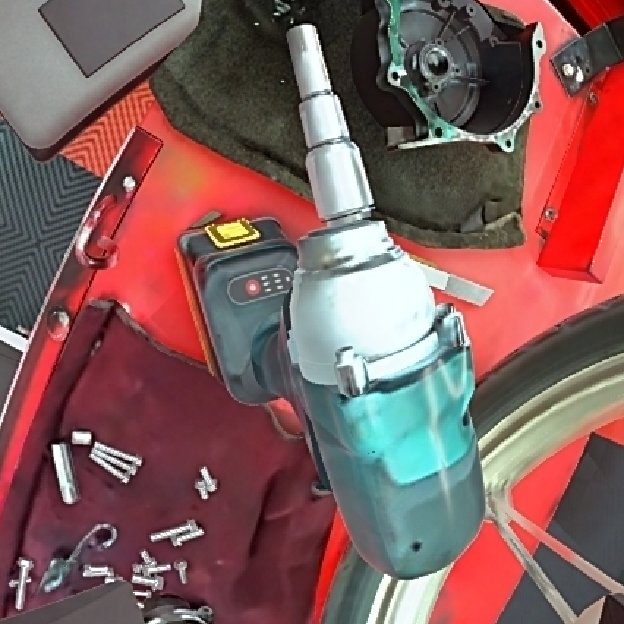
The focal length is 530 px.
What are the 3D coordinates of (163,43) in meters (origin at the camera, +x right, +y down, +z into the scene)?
(-0.256, -0.425, 0.765)

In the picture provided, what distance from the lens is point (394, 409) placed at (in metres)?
0.167

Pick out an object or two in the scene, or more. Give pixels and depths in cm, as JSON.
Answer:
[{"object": "engine cover", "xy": [422, 72], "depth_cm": 39.3}]

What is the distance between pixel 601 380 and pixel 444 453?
0.829ft

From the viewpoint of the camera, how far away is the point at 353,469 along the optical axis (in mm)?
177

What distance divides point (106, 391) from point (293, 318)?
0.246m

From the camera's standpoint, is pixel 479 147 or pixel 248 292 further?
pixel 479 147

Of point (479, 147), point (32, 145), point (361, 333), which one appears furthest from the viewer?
point (32, 145)

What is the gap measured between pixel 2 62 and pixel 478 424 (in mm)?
817

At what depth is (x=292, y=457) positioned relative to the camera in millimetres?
425

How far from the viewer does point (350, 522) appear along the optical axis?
7.52 inches

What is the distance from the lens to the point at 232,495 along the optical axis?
0.421m

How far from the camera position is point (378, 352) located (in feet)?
0.545

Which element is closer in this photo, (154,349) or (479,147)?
(154,349)

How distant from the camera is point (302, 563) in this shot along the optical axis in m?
0.431

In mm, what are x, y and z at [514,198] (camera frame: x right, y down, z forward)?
(194, -108, 473)

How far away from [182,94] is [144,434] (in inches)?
9.87

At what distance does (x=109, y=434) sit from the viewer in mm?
375
